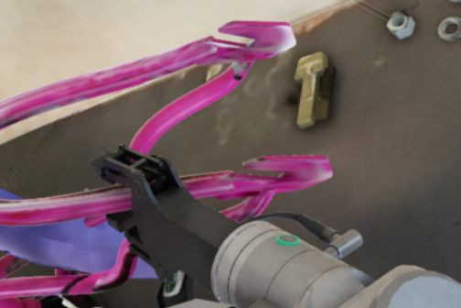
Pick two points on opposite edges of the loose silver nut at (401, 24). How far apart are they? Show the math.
Physical size ≈ 2.6 cm
Edge pixels: (391, 14), (411, 34)
Size in pixels = √((411 − 391)² + (34 − 14)²) = 28 px
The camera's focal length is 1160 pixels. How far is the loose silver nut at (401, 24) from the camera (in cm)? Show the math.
Distance from the camera = focal length × physical size ÷ size in pixels = 1160 × 2.6 ÷ 28 = 107.7 cm
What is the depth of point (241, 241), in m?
0.68
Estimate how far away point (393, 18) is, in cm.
104.5
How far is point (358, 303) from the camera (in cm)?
60.5
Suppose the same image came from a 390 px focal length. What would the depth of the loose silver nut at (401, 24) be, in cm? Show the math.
Distance from the camera = focal length × physical size ÷ size in pixels = 390 × 2.6 ÷ 28 = 36.2 cm
